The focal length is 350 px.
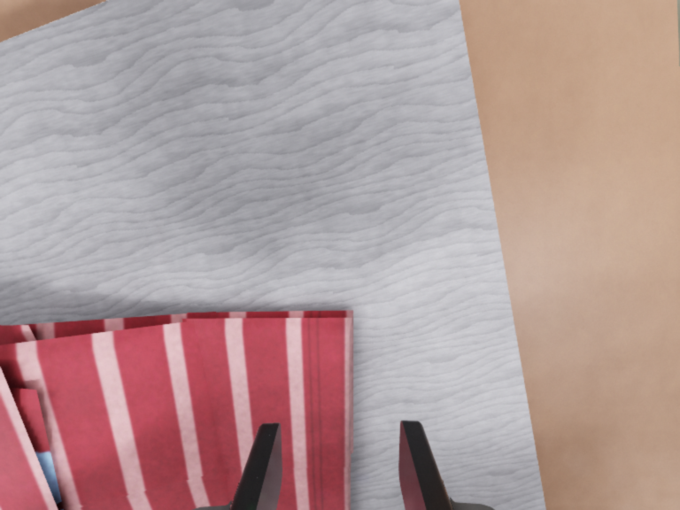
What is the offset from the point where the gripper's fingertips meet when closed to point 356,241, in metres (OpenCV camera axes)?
(0.007, -0.066, 0.036)

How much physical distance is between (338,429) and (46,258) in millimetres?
152

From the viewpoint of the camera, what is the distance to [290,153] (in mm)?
135

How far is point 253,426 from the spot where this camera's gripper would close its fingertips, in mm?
73

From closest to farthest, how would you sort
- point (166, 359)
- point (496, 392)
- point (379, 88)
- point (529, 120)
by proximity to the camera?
point (379, 88), point (166, 359), point (496, 392), point (529, 120)

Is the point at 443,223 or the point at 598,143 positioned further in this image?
the point at 598,143

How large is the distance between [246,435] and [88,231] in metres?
0.12

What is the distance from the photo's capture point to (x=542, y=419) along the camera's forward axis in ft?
0.88

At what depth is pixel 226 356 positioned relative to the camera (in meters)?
0.15

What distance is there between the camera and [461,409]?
0.571 ft

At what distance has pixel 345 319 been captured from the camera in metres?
0.15

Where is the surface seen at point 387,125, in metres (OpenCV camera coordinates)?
(0.018, -0.050, 0.132)

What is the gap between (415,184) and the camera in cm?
13.9

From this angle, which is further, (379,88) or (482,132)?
(482,132)

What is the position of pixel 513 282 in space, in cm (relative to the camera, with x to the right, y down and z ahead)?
(11.7, 1.9, 23.2)

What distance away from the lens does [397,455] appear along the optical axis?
0.18 m

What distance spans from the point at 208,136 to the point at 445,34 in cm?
9.5

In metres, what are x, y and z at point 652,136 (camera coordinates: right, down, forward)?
(0.184, -0.069, 0.203)

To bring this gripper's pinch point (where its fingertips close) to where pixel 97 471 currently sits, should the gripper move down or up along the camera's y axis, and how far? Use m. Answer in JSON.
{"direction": "down", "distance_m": 0.036}

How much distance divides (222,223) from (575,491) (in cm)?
35.8

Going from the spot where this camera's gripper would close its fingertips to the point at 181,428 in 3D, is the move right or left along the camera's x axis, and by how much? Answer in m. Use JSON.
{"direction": "left", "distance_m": 0.074}

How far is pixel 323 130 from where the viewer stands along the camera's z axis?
13.3 cm

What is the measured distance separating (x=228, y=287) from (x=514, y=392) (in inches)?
5.78

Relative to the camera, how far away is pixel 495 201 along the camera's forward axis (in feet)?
0.70

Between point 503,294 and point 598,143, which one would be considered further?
point 598,143

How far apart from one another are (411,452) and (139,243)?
13.1 cm

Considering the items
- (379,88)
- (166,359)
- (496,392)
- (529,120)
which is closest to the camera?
(379,88)
